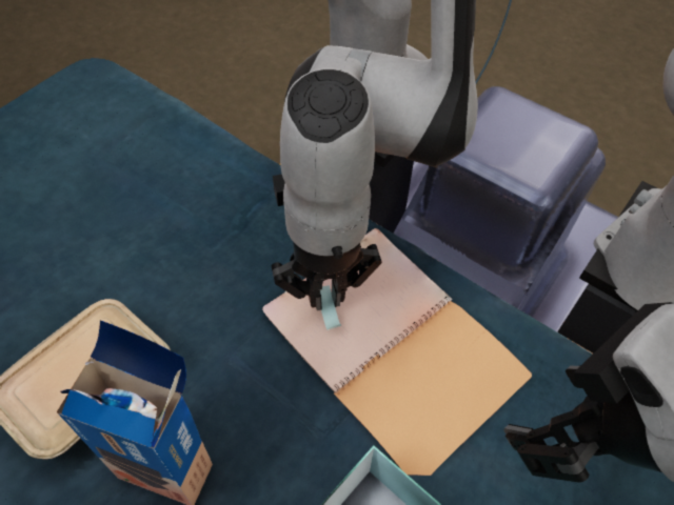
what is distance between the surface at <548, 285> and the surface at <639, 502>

About 24.0 inches, straight-line.

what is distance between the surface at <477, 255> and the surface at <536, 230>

About 5.3 inches, straight-line.

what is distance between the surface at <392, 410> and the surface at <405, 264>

About 8.4 inches, straight-line.

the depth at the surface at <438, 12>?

21.5 inches or so.

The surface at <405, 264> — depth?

Somewhere near 35.0 inches.

